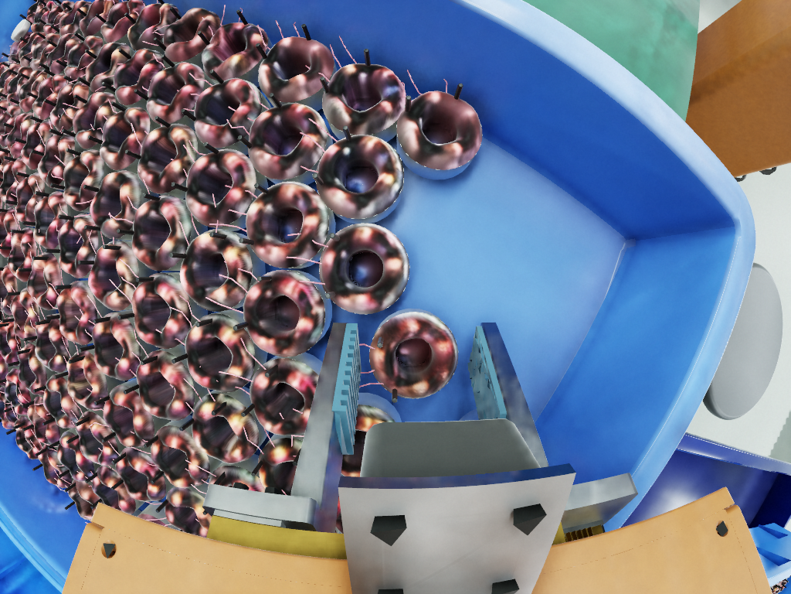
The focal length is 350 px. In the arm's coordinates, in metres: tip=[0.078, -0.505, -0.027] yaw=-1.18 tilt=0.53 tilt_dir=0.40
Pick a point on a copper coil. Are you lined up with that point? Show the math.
Copper coil: pixel (415, 363)
Where the gripper would land: (412, 339)
Error right in the picture ≈ 0.001 m
Error up in the picture ≈ -0.011 m
Picture right, in the arm's axes = (cos(yaw), sin(yaw)) = (cos(-1.18), sin(-1.18)) = (0.381, -0.925)
Picture up, in the arm's axes = (-sin(yaw), cos(yaw)) = (0.925, 0.381)
Move = error right × picture right + error up × picture up = 0.001 × (0.381, -0.925) + (-0.011) × (0.925, 0.381) = (-0.010, -0.005) m
Target = tip + move = (0.078, -0.505) + (-0.010, -0.005) = (0.068, -0.510) m
Distance to move = √((-0.010)² + (-0.005)²) = 0.011 m
Lined up (within 0.02 m)? 0.011 < 0.02, so yes
